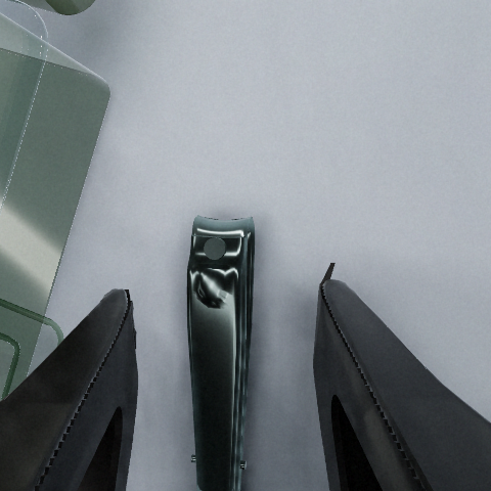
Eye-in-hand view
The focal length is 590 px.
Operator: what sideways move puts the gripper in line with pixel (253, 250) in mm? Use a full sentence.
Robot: The sideways correction needed to align the end effector with pixel (253, 250) is 5 millimetres right.
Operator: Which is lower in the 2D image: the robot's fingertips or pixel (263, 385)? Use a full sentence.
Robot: Pixel (263, 385) is lower in the 2D image.
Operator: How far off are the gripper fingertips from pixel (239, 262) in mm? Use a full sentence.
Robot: The gap from the gripper tips to pixel (239, 262) is around 10 millimetres.
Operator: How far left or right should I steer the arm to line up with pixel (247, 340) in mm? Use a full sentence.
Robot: The arm's lateral step to align the jaws with pixel (247, 340) is 4 millimetres right.
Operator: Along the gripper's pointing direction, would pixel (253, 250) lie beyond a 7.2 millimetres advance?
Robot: Yes.
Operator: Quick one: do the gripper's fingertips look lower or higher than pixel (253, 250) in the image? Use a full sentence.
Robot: The gripper's fingertips are lower in the image.
